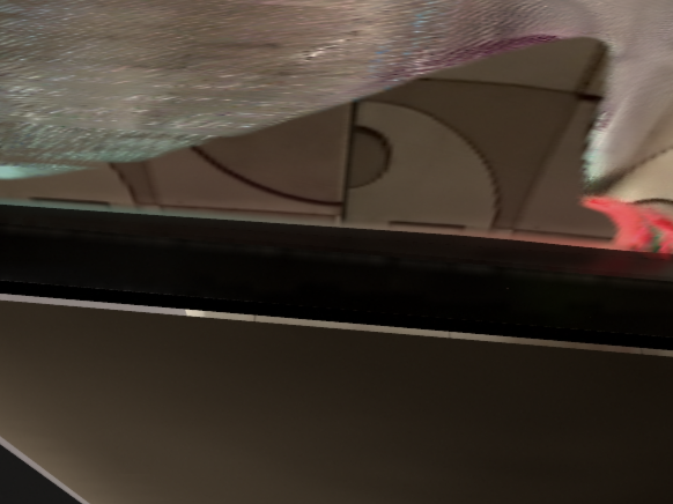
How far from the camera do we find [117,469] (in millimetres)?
660

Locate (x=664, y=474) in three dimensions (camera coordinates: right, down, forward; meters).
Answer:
(0.307, 0.209, 0.542)

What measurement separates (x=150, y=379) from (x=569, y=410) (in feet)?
1.018

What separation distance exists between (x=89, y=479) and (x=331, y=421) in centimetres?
38.9

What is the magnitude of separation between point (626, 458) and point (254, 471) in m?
0.365

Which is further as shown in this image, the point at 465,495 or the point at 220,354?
the point at 465,495

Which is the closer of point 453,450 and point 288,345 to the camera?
point 288,345

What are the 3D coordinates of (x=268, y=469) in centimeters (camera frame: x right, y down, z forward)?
(-7.1, 23.0, 61.8)

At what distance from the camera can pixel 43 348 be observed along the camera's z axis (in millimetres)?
402

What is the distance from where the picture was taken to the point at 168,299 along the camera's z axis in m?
0.349

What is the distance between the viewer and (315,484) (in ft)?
2.158

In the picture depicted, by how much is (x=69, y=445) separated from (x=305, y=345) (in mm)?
359

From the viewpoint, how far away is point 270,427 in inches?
19.89

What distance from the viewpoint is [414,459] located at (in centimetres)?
55.5

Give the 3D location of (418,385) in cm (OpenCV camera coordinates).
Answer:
(5.7, 9.4, 41.1)

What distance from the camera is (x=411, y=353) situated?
370 millimetres

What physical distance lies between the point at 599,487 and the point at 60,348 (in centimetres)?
52.3

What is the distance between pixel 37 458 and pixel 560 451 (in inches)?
21.22

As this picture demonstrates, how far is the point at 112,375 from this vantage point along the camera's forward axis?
1.420ft

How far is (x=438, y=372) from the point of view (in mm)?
391

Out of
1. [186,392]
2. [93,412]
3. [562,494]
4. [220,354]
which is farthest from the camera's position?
[562,494]

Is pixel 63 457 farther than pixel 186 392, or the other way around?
pixel 63 457

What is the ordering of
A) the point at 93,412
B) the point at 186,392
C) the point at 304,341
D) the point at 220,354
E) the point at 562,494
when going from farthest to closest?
the point at 562,494, the point at 93,412, the point at 186,392, the point at 220,354, the point at 304,341
